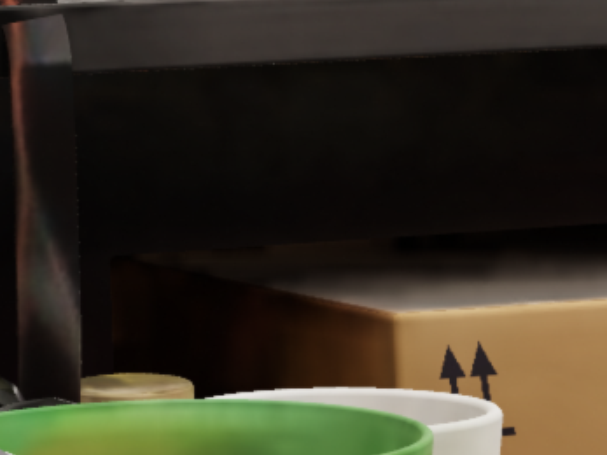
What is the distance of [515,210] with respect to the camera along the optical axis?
2.251 m

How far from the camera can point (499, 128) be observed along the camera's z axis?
2.245 m

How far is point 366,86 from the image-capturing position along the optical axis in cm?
221.6

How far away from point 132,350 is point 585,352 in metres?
0.287

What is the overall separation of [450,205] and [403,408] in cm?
102.8

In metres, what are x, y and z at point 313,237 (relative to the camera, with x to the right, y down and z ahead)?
(0.005, 0.004, 2.210)

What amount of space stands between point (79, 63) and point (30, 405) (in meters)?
0.534

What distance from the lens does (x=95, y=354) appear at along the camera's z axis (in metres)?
2.171

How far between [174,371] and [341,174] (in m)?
0.261

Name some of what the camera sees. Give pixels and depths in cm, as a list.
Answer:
- green bowl [142, 438]: 113.1 cm

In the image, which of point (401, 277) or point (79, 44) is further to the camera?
point (401, 277)

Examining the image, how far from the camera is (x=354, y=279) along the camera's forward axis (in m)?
1.906

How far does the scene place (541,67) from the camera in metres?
2.251

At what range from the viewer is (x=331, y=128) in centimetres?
221.0

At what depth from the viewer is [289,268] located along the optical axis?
1.958 meters

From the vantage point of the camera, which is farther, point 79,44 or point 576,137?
point 576,137

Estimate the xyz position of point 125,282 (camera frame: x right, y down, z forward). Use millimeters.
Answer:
(-76, 23, 2024)
